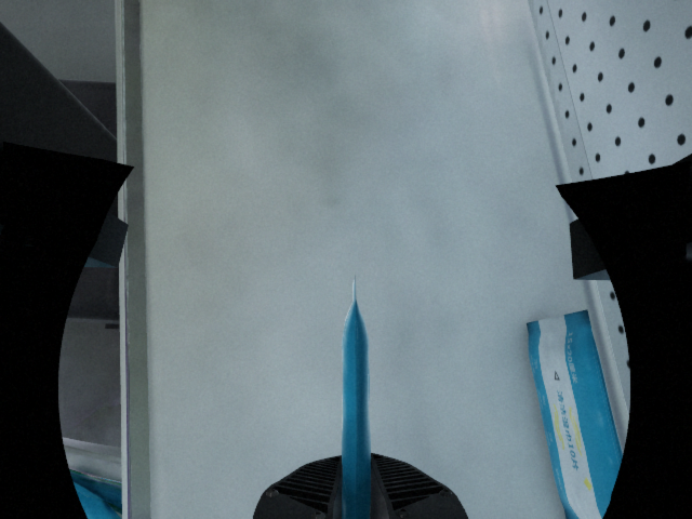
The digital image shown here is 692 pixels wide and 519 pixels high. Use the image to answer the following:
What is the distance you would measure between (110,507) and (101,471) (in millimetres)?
39

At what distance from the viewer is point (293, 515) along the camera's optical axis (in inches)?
5.16

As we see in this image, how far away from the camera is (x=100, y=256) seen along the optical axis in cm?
2.1

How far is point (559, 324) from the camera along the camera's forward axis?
288mm

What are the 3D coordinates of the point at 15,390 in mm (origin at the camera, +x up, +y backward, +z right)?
(-4, -15, -11)

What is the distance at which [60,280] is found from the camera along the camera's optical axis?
1.6 centimetres

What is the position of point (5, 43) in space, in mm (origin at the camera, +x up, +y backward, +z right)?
(256, -546, -404)

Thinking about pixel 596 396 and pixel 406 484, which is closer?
pixel 406 484

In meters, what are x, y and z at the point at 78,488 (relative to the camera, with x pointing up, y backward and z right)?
(-0.241, -0.484, -0.282)

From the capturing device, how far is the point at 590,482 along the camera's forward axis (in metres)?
0.262

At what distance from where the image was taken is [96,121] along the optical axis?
0.753m

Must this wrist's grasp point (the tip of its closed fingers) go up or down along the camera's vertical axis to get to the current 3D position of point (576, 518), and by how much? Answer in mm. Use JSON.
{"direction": "down", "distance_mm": 73}

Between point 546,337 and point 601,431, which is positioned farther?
point 546,337

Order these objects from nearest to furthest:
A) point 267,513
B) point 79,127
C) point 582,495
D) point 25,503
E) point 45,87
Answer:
point 25,503, point 267,513, point 582,495, point 45,87, point 79,127

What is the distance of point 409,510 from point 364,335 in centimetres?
6.0

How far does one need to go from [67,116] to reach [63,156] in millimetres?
795

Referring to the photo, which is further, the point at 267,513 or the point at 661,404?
the point at 267,513

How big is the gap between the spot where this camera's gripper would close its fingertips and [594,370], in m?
0.152

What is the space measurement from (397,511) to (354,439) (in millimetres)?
38

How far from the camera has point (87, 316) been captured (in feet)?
2.711

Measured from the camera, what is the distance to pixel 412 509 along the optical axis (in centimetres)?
13.4

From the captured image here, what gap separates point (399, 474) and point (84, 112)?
76.1cm

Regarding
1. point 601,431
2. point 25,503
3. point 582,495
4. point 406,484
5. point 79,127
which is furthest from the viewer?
point 79,127

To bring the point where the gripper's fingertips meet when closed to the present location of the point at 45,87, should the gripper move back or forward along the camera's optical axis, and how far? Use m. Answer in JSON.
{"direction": "forward", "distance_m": 0.438}

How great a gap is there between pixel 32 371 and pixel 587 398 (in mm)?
292

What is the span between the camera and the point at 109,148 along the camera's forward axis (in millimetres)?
794

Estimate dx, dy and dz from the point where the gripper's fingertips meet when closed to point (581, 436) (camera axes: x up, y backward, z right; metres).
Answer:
(-0.011, -0.084, 0.133)
